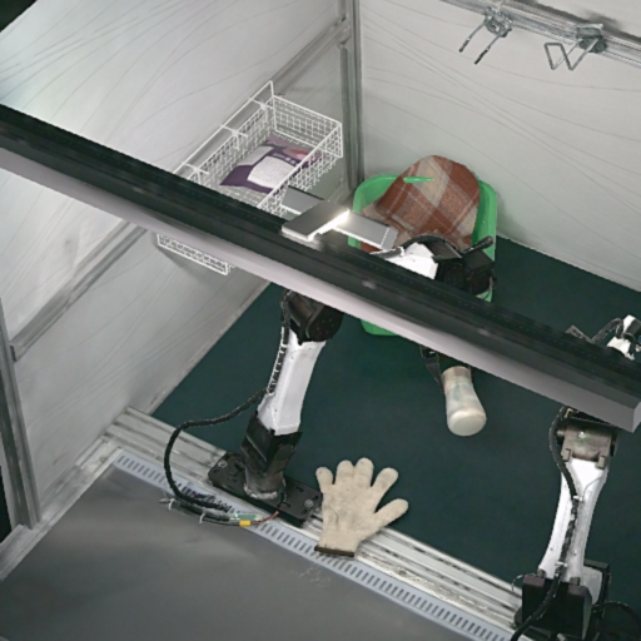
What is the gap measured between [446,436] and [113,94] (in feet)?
2.81

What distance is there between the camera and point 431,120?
13.650 feet

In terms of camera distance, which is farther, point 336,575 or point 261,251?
point 336,575

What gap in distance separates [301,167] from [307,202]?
2.781ft

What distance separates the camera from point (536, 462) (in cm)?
381.0

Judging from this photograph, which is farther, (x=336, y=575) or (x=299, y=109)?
(x=299, y=109)

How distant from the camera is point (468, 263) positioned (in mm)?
3706

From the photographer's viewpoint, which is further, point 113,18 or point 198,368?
point 198,368

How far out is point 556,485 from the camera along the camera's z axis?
3.77m

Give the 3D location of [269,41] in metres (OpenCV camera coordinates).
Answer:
(-0.089, -0.492, 3.903)

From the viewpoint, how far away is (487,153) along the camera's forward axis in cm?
412.8

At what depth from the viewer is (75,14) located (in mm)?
3356

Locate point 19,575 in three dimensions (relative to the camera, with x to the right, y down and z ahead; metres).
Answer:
(-0.501, 0.424, 3.681)

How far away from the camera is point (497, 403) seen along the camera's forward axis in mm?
3912

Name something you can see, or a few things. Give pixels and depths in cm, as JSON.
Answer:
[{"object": "cream work glove", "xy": [348, 495], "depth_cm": 375.8}, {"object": "white jar", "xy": [466, 401], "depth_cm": 372.1}]

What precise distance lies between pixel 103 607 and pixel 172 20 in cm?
96.6

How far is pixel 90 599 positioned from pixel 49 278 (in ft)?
1.76

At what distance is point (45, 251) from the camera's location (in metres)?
3.51
